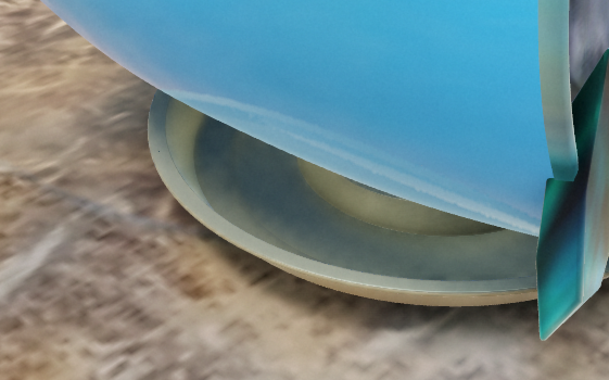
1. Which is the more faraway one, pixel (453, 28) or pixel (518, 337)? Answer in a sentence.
Depth comparison of pixel (453, 28) and pixel (518, 337): the farther is pixel (518, 337).
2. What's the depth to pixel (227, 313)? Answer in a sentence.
Along the camera's viewing axis, pixel (227, 313) is 21 cm out.
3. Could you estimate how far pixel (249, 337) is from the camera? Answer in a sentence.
Pixel (249, 337) is at a depth of 21 cm.
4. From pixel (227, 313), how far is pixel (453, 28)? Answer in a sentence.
Going straight from pixel (227, 313) to pixel (453, 28) covers 10 cm.
